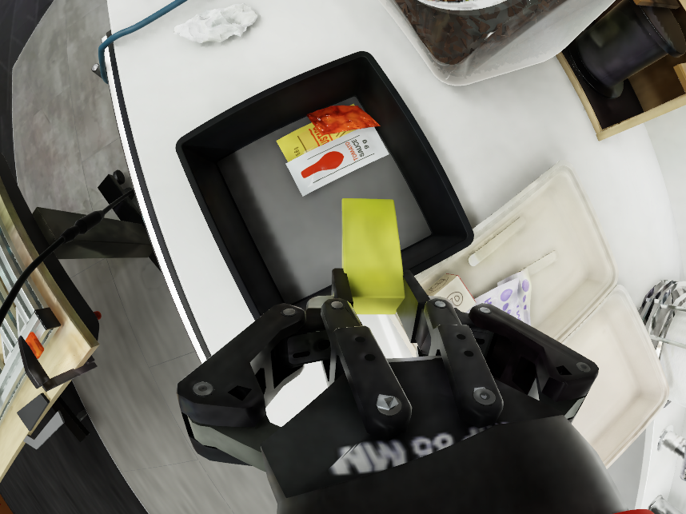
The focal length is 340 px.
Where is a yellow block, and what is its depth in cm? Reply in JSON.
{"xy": [376, 250], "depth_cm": 16.8}
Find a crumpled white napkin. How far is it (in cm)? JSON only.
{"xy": [231, 18], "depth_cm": 27.5}
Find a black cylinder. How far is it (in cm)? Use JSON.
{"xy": [608, 57], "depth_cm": 21.2}
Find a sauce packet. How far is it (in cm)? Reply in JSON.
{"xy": [346, 147], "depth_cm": 27.6}
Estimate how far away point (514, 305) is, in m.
0.258
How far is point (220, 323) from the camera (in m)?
0.289
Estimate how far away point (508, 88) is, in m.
0.275
